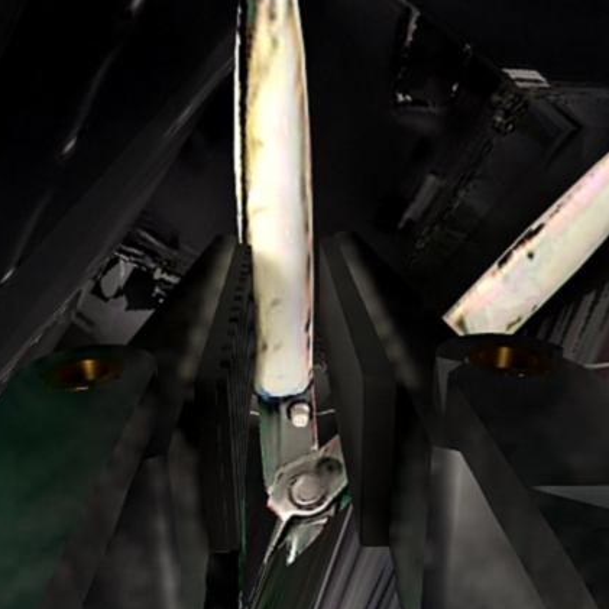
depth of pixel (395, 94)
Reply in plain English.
From the lens, pixel (395, 94) is about 189 millimeters away.
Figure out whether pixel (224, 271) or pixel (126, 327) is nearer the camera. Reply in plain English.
In this photo, of pixel (126, 327) and pixel (224, 271), the one closer to the camera is pixel (224, 271).
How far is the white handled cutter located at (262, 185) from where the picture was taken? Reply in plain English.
Looking through the camera, the white handled cutter located at (262, 185) is about 102 millimeters away.
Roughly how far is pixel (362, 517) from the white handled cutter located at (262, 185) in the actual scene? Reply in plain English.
distance from pixel (362, 517) to the white handled cutter located at (262, 185) is roughly 62 millimeters
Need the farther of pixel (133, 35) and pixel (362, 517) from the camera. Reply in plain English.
Of the pair pixel (133, 35) and pixel (362, 517), the one farther out is pixel (133, 35).
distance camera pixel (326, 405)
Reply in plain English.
The distance between the lens and pixel (326, 405) is 220 millimeters.
